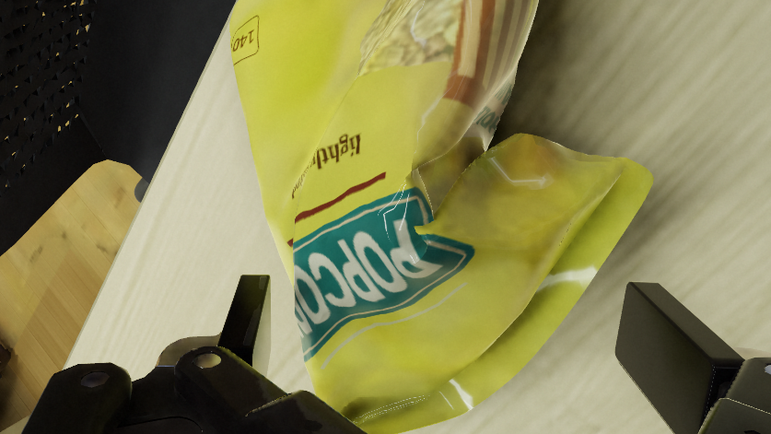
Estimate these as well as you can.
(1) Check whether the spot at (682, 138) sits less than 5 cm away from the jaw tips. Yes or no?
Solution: No.
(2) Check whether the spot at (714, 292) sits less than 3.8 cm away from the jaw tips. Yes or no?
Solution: No.
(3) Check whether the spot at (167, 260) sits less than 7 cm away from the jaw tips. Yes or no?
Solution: No.
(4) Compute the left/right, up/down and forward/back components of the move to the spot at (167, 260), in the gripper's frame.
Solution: Left: 10.1 cm / down: 3.8 cm / forward: 10.8 cm.
